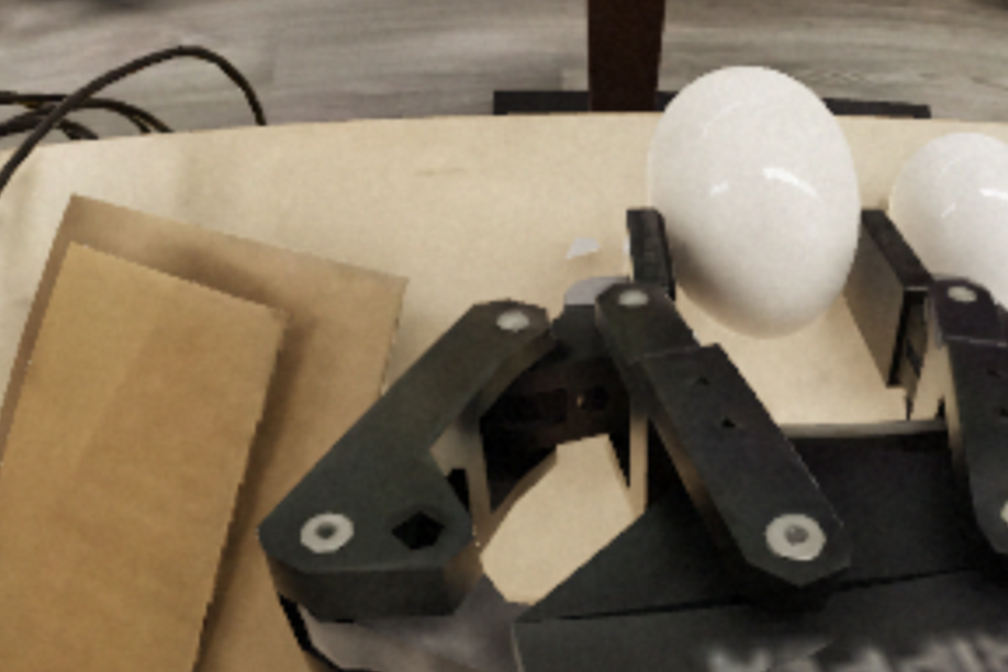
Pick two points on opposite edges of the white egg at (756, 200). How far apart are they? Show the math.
True size ≈ 5.6 cm
Endpoints: (711, 74), (804, 330)
Size in the image = sqrt((804 - 711)^2 + (330 - 74)^2) = 272 px
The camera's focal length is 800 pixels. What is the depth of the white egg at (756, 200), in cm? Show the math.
Distance = focal length * true size / size in the image = 800 * 5.6 / 272 = 16.5 cm
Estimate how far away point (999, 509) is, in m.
0.075
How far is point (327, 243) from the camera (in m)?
0.222
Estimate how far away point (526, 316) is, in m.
0.119
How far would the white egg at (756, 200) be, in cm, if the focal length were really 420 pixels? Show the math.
Distance = focal length * true size / size in the image = 420 * 5.6 / 272 = 8.6 cm
